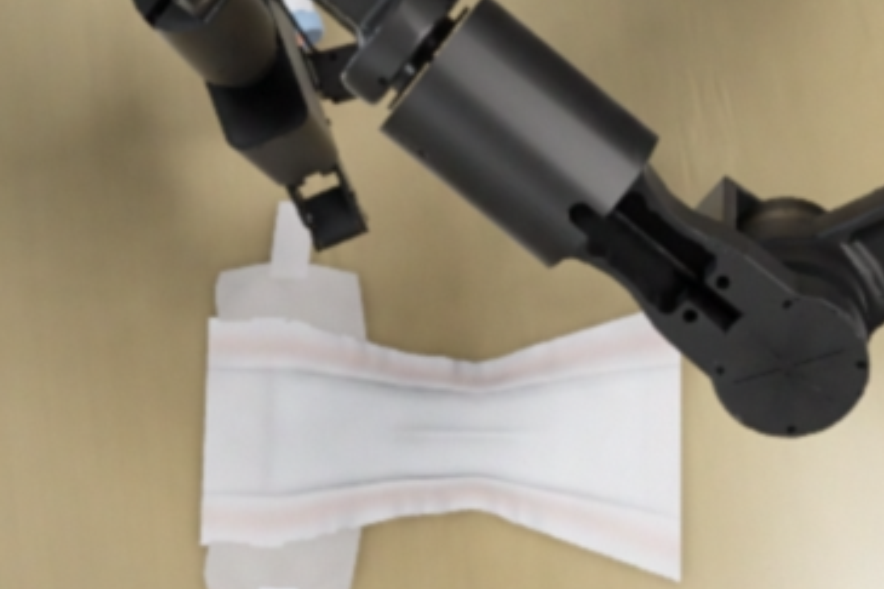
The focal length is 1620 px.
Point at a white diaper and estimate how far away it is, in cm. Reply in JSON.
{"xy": [299, 345], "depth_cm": 110.9}
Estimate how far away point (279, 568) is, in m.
1.09
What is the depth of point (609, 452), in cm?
108.4
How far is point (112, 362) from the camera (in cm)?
111.9
